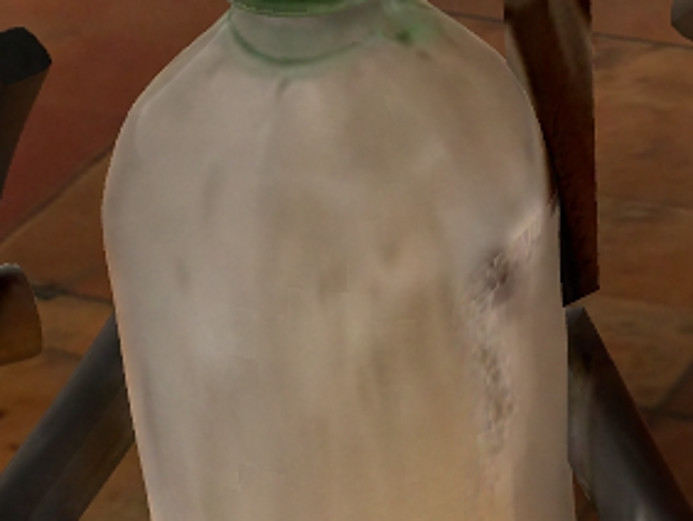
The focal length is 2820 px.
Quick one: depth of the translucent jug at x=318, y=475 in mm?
1044 millimeters.

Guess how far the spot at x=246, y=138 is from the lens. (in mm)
1006 millimeters.

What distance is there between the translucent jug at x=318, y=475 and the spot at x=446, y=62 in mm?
159 millimeters.

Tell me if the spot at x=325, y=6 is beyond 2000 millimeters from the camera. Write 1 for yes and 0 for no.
0

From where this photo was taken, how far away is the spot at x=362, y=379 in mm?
1017 millimeters.

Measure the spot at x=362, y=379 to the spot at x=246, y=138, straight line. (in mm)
96 millimeters.

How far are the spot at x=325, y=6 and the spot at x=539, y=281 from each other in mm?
140 millimeters.

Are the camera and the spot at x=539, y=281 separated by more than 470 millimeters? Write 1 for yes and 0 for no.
1

